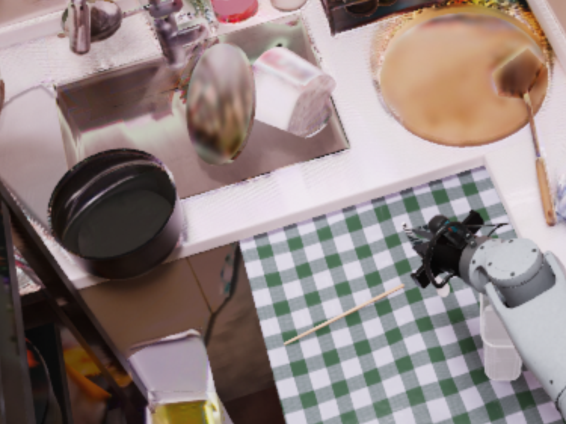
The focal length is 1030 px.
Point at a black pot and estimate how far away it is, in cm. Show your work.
Position in the image: (116, 222)
Edge pixels: (87, 157), (146, 273)
Size in pixels = sqrt((146 - 87)^2 + (273 - 157)^2) = 130 px
True size: about 24.9 cm
Depth = focal length * true size / size in pixels = 1030 * 24.9 / 130 = 197.3 cm
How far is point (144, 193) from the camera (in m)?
1.979
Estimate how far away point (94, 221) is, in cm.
195.6
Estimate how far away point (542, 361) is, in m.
1.273
